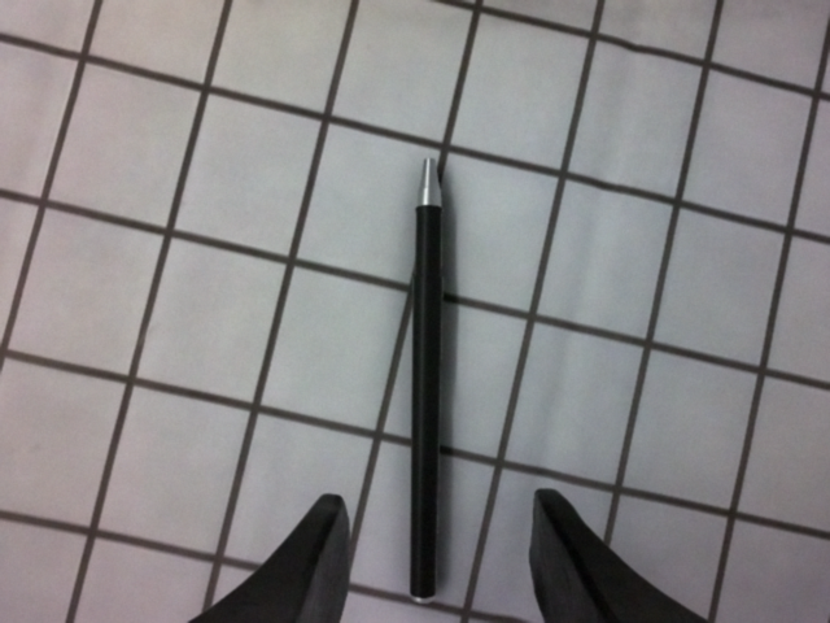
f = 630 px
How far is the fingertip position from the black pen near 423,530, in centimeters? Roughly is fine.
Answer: 3 centimeters.
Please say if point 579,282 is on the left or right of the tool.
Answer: For point 579,282, it's right.
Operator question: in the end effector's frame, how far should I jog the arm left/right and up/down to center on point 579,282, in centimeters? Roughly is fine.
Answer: To center point 579,282 on the tool axis, the gripper moves 5 centimeters right and 5 centimeters up.
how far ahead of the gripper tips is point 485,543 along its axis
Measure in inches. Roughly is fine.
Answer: 1 inch forward.
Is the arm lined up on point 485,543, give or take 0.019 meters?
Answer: no
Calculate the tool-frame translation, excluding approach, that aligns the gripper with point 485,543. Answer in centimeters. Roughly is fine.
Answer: The gripper should go 2 centimeters right and 3 centimeters down.
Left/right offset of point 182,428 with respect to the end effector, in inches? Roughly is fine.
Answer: 3 inches left, roughly.
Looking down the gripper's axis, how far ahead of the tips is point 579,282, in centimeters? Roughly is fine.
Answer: 6 centimeters ahead.
